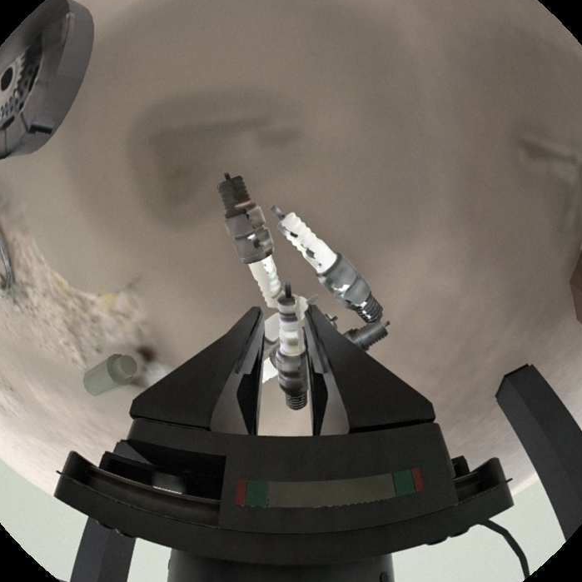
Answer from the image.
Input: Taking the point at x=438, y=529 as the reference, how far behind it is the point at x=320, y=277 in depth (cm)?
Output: 9.9
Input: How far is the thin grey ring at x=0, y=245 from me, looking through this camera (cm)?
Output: 11.8
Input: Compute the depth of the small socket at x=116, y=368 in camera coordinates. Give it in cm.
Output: 15.4
